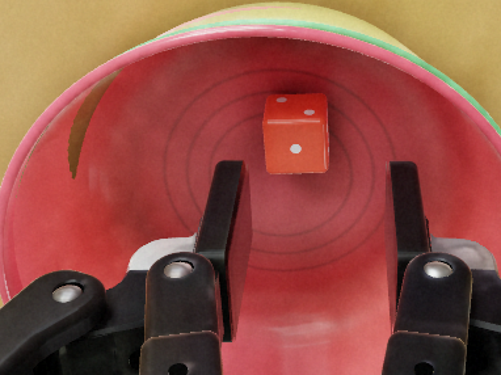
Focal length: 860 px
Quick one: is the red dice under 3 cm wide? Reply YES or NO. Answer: YES
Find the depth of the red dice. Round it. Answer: Roughly 21 cm
